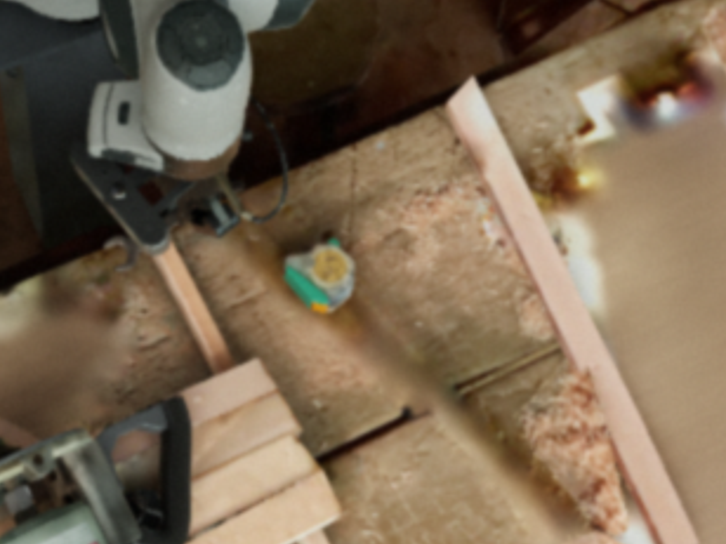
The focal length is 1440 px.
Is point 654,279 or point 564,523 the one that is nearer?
point 564,523

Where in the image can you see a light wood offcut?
[255, 538]

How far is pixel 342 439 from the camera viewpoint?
1.445 metres

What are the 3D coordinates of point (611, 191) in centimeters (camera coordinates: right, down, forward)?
(26.8, -8.7, 159.5)

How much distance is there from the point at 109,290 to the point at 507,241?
1.388ft

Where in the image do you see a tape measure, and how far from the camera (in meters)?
(321,272), 1.470 meters

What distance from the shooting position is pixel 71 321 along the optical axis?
4.729ft

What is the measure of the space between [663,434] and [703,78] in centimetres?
42.3

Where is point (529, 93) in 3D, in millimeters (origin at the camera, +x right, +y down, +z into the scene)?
(183, -198, 1623)

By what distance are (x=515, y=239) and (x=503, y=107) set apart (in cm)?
16.6

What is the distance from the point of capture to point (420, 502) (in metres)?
1.435

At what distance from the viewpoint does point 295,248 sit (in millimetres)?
1511

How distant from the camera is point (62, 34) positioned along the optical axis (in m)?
1.548

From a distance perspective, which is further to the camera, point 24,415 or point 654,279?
point 654,279

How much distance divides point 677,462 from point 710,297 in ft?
0.617

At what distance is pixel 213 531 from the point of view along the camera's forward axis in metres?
1.329

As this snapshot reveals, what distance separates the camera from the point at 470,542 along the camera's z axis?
142.9 cm

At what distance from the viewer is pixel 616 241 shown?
1574mm
